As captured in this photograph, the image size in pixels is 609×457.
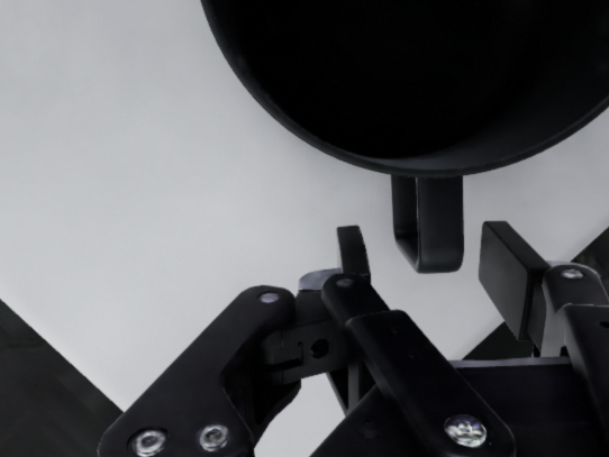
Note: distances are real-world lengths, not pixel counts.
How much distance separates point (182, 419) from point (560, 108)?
137mm

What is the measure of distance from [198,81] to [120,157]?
48mm

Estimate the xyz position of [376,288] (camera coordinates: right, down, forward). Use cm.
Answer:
(3.2, 2.7, 23.2)

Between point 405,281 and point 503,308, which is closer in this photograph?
point 503,308

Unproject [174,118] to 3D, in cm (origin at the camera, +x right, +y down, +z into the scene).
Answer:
(-5.7, -4.8, 22.4)

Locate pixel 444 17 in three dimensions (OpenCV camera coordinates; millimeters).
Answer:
(57, -86, 214)

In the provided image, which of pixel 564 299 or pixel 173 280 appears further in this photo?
pixel 173 280

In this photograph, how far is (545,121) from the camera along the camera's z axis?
0.509 ft

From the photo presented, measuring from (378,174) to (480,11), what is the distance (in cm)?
7.6

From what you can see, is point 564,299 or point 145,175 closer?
point 564,299

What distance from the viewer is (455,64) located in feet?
0.708

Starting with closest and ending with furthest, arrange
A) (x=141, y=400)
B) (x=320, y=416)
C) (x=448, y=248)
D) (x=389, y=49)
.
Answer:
(x=141, y=400)
(x=448, y=248)
(x=389, y=49)
(x=320, y=416)

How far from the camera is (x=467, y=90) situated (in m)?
0.216

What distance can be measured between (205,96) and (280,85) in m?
0.035

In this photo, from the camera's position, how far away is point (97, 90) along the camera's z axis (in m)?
0.223

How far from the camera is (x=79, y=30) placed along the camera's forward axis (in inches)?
8.68

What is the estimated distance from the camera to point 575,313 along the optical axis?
0.100m

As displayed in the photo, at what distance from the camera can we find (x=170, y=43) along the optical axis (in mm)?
221

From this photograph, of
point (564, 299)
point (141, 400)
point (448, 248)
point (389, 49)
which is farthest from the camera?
point (389, 49)

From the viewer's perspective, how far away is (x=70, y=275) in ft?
0.767

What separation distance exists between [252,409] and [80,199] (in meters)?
0.160

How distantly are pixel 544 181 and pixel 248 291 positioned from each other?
0.158 metres

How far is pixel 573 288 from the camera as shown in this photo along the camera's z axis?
0.119 metres
